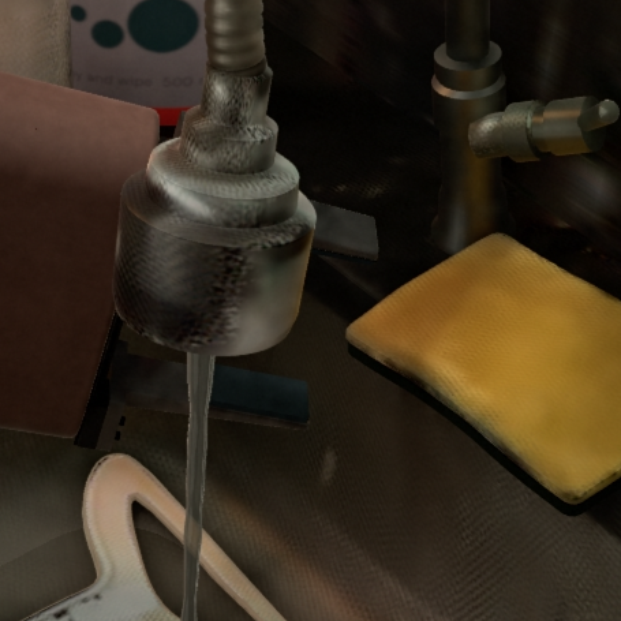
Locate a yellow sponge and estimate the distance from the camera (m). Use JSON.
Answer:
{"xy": [535, 391], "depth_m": 0.695}

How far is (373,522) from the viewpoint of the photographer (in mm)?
801

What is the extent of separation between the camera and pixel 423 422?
0.75 m

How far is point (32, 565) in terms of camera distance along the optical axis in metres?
0.82

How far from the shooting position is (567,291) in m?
0.73

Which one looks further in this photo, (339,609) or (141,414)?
(141,414)

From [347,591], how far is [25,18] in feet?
0.95

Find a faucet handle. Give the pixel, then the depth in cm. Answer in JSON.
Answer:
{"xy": [582, 131], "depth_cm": 70.7}

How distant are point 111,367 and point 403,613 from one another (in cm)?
18.5

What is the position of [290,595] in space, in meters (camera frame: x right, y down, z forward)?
(-0.009, 0.129, 0.820)

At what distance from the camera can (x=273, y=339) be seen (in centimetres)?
53.8

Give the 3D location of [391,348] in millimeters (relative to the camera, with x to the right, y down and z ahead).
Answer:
(31, 15, 714)

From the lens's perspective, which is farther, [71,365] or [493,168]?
[493,168]

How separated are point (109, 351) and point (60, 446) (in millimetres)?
195

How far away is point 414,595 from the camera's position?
0.79 meters

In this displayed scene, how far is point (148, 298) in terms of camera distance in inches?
20.71

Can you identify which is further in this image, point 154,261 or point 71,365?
point 71,365

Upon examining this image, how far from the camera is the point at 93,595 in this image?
785mm

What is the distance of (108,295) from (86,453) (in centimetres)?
23.1
